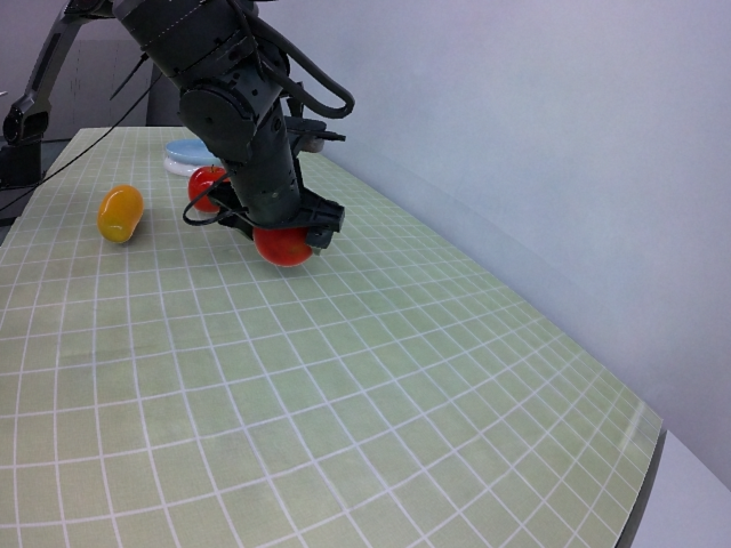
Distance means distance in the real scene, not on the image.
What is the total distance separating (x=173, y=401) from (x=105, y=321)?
0.125 meters

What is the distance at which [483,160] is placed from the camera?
61.9 centimetres

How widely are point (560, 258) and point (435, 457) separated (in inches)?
16.18

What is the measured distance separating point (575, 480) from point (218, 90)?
441 millimetres

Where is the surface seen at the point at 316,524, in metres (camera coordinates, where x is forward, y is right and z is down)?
(0.192, -0.033, 0.171)

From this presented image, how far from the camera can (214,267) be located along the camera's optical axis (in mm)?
411

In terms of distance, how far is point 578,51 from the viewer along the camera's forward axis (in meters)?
0.421

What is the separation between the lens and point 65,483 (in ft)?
0.466

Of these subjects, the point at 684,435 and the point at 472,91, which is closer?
the point at 684,435

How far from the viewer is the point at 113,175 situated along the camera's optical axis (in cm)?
56.5

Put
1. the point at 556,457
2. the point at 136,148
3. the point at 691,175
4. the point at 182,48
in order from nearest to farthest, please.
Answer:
the point at 182,48, the point at 556,457, the point at 691,175, the point at 136,148

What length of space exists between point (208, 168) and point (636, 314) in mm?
717

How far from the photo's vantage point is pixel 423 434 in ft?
0.934

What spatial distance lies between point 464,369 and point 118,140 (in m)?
1.033

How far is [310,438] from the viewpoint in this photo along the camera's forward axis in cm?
25.3

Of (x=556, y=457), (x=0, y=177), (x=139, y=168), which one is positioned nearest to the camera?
(x=556, y=457)

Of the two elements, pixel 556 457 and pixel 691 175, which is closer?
pixel 556 457

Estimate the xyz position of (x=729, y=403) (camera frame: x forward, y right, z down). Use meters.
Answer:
(0.277, 0.534, 0.190)

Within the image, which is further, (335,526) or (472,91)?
(472,91)

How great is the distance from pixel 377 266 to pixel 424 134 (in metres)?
0.382

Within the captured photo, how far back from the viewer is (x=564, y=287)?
51.6 centimetres

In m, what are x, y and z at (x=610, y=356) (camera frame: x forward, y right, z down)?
(0.452, 0.396, 0.134)

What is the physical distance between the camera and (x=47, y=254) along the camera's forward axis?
0.318m
